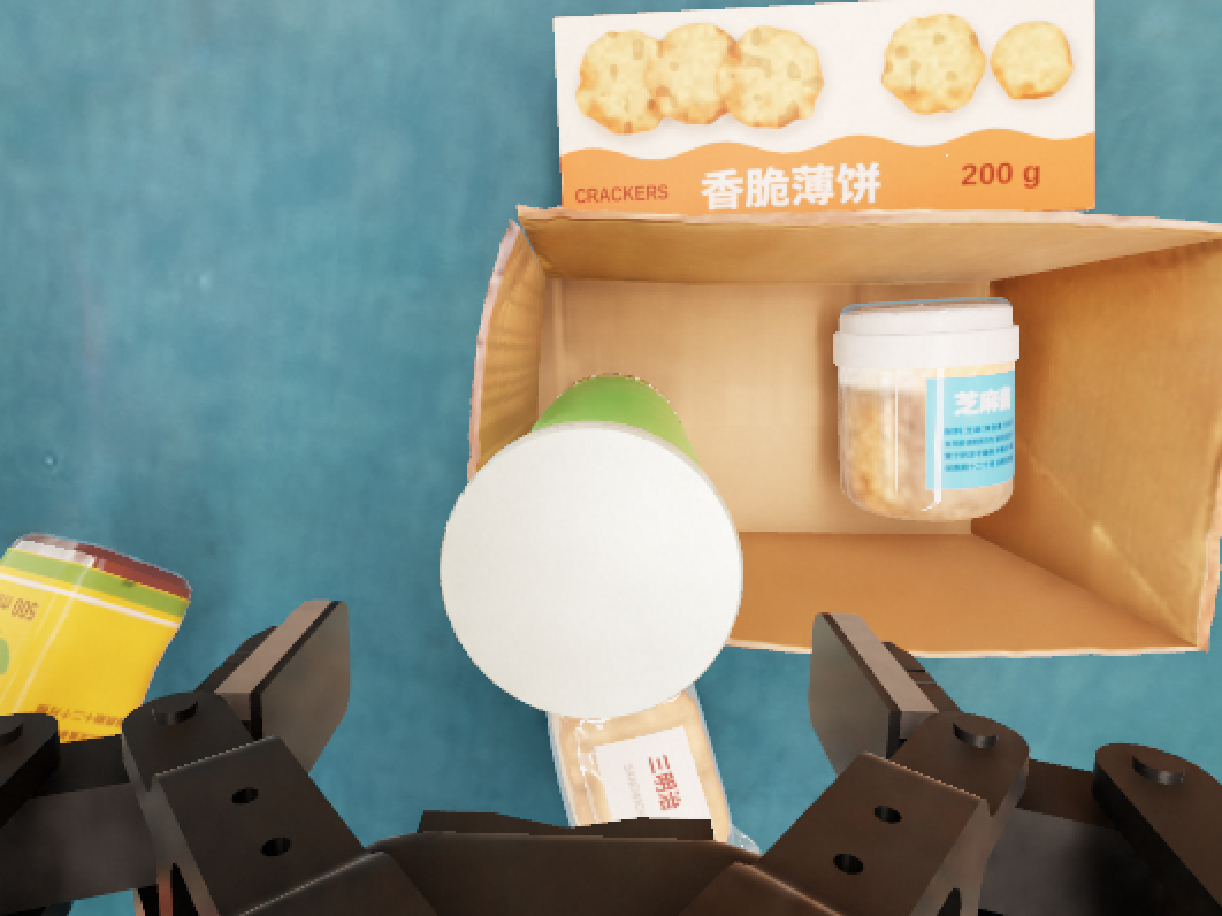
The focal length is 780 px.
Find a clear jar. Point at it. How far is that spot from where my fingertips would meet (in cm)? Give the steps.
Where the fingertips would meet: pixel (580, 642), depth ≈ 15.0 cm
Clear jar: pixel (884, 470), depth ≈ 32.8 cm
Forward = object depth - fingertip depth = 32.8 - 15.0 = 17.8 cm
Right of the fingertips ≈ 12.7 cm
Down from the fingertips ≈ -2.0 cm
Total distance = sqrt(forward^2 + right^2 + down^2) = sqrt(17.8^2 + 12.7^2 + (-2.0)^2) = 22.0 cm
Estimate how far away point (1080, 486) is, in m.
0.311
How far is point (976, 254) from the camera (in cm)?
29.6
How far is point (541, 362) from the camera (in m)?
0.392
